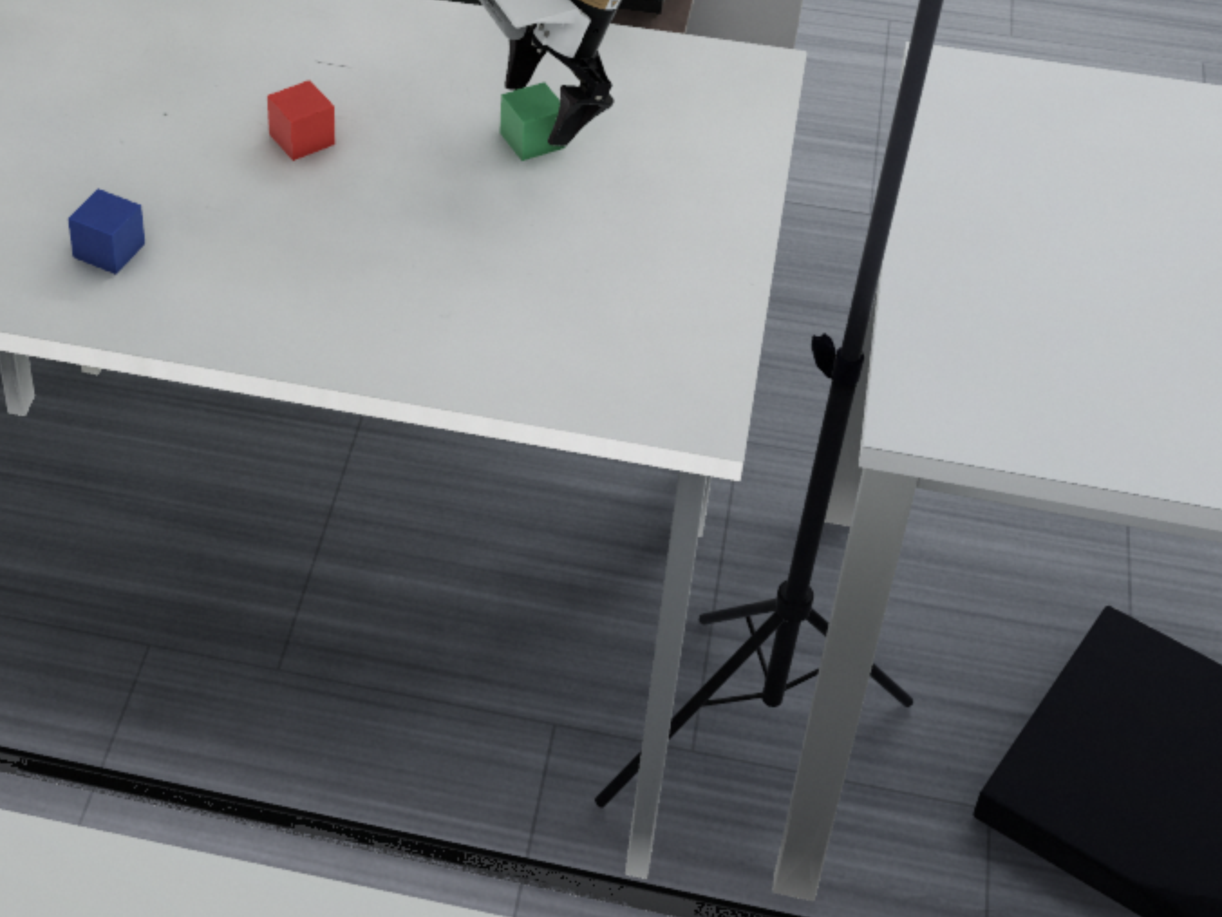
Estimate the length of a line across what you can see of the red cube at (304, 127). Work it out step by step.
Physical size ≈ 7.1 cm
Endpoints: (289, 87), (314, 153)
Size in pixels = √((314 - 289)² + (153 - 87)²) = 71 px
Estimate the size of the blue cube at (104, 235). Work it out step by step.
Physical size ≈ 7.0 cm
Endpoints: (92, 265), (120, 197)
Size in pixels = √((120 - 92)² + (265 - 197)²) = 74 px
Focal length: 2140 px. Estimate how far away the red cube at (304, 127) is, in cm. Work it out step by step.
Depth = focal length · physical size / size in pixels = 2140 · 7.1 / 71 = 214.0 cm
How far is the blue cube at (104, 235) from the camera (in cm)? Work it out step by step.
Depth = focal length · physical size / size in pixels = 2140 · 7.0 / 74 = 202.4 cm
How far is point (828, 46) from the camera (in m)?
3.509
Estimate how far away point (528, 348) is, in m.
1.955
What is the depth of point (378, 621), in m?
2.636
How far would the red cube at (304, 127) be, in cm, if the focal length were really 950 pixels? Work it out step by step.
Depth = focal length · physical size / size in pixels = 950 · 7.1 / 71 = 95.0 cm
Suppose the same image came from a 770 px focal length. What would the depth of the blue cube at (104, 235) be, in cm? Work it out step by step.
Depth = focal length · physical size / size in pixels = 770 · 7.0 / 74 = 72.8 cm
